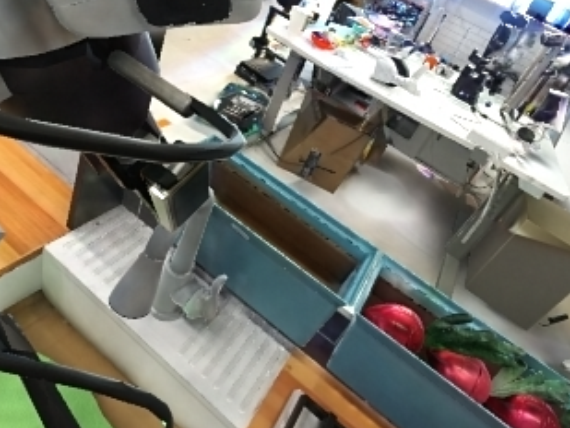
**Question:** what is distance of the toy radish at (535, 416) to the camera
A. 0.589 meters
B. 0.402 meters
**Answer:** B. 0.402 meters

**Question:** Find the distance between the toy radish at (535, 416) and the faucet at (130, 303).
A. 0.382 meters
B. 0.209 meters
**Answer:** A. 0.382 meters

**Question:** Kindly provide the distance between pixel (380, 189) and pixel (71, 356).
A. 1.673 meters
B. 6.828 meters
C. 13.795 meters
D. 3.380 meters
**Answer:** A. 1.673 meters

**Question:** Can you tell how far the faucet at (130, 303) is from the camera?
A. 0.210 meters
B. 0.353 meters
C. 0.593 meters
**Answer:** B. 0.353 meters

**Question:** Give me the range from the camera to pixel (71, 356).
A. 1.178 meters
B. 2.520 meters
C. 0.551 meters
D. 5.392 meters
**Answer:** C. 0.551 meters

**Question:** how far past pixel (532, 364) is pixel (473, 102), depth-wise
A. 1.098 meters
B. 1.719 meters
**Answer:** A. 1.098 meters

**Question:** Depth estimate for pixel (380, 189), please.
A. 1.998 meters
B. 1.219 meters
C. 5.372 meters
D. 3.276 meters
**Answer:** A. 1.998 meters

